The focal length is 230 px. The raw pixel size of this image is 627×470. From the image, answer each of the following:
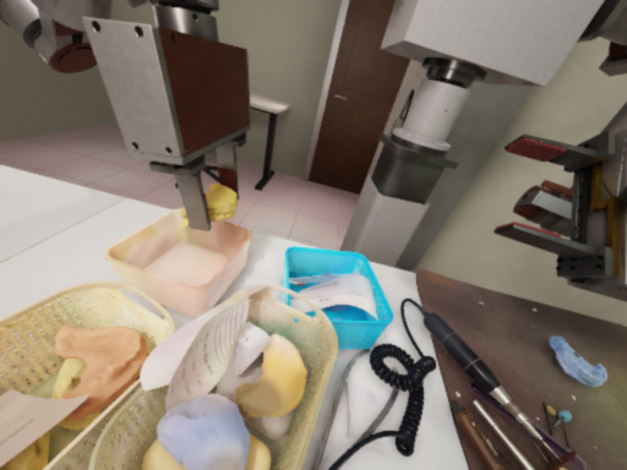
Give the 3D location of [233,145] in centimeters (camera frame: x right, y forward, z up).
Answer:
(-9.7, 28.1, 10.9)

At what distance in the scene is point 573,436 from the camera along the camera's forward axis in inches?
10.98

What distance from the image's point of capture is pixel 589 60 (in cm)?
94.2

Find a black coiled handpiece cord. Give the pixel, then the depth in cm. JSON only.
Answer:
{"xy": [414, 405], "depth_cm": 25.3}

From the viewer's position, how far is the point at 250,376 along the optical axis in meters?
0.223

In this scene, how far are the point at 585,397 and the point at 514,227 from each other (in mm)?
336

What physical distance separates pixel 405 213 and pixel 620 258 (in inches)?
15.54

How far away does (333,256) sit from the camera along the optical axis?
1.233 feet

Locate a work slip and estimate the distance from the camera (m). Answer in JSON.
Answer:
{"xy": [217, 346], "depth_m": 0.219}

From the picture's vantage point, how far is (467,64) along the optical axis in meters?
0.421

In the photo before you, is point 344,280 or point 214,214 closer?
point 214,214

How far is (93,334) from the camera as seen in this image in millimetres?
201

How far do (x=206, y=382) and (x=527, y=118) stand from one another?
5.536ft

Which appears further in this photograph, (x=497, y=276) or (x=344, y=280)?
(x=497, y=276)

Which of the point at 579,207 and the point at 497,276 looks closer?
the point at 579,207

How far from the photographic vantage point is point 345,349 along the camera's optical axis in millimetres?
302

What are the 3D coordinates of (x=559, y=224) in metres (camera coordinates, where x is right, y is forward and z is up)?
(0.539, 0.510, 0.023)

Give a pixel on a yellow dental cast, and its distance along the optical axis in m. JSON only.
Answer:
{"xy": [218, 193], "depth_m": 0.284}

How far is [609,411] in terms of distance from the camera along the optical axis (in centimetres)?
31.7

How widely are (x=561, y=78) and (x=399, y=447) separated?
1599mm
